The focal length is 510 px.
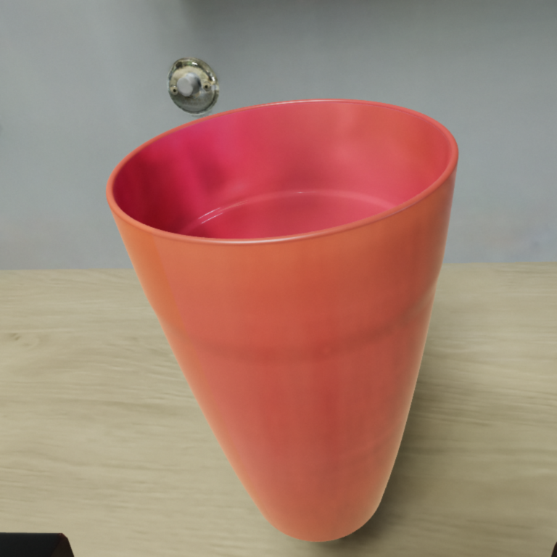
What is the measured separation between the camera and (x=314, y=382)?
0.111 meters

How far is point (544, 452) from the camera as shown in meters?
0.231

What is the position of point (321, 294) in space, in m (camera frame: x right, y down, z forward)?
(0.008, 0.003, 0.095)

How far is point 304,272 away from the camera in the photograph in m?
0.091

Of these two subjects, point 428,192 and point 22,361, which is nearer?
point 428,192

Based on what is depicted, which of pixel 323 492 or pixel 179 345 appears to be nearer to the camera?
pixel 179 345

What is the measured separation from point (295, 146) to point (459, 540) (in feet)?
0.551

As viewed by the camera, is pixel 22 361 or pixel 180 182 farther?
pixel 22 361

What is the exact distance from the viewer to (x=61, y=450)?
0.279 m

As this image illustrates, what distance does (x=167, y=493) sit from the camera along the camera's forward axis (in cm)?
24.5

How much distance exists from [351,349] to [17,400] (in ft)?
0.935

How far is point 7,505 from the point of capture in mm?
254

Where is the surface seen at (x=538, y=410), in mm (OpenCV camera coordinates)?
(128, 65, 250)

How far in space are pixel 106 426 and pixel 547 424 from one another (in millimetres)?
231

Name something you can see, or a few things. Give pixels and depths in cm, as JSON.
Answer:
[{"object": "red cup", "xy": [265, 309], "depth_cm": 9.6}]

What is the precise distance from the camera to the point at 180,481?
0.249 meters

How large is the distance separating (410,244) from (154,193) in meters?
0.075

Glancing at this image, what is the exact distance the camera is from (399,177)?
0.474 feet
